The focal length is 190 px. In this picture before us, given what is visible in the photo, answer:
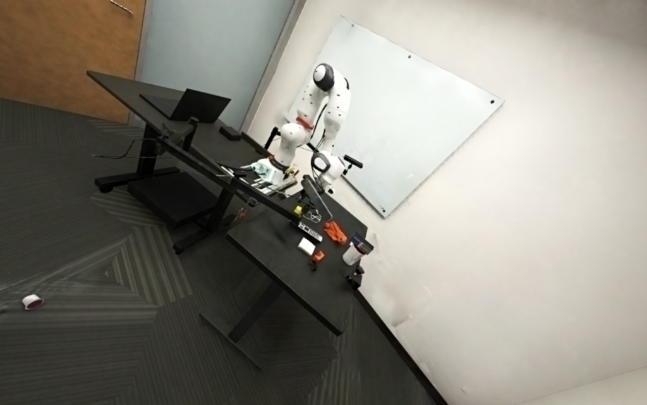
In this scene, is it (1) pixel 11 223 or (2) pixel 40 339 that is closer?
(2) pixel 40 339

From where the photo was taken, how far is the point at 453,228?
62.74 inches

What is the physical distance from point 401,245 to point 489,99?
52.20 inches

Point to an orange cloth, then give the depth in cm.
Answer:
(332,226), 124.0 cm

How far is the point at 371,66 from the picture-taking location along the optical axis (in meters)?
1.893

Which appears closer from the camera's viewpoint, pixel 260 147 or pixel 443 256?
pixel 260 147

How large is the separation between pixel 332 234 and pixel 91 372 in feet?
4.102

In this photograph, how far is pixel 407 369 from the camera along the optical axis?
182.4 centimetres

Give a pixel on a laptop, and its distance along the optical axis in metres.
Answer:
(195,108), 1.214 metres

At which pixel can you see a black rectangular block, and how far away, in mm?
[360, 241], 1030 mm

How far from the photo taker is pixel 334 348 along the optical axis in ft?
5.123

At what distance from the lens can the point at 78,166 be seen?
1468mm

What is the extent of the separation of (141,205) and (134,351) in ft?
3.389

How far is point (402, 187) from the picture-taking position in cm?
177.8

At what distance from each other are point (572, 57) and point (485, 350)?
2.101 metres

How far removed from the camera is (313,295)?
0.777 metres

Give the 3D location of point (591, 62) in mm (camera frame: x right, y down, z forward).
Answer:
(1619, -847, 1165)

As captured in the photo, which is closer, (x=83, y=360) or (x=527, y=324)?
(x=83, y=360)

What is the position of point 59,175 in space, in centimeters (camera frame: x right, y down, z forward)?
(-184.3, -18.8, 134.5)

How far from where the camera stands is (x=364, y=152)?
77.45 inches
